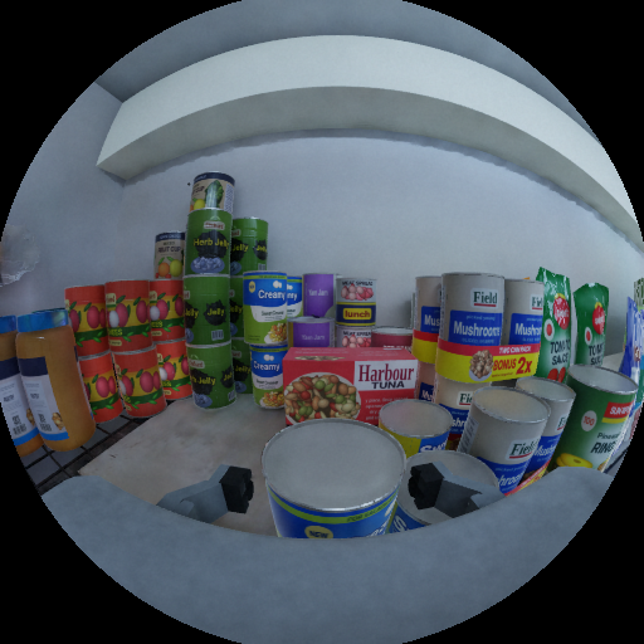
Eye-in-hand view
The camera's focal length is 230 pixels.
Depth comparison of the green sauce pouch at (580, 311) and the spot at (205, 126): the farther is the spot at (205, 126).
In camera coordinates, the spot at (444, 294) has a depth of 8.5 inches.
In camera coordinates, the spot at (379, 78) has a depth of 10.5 inches.
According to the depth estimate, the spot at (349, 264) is 18.4 inches from the camera.
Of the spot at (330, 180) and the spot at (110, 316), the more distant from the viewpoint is the spot at (330, 180).
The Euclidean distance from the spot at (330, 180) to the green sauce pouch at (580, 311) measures 22.3 inches.
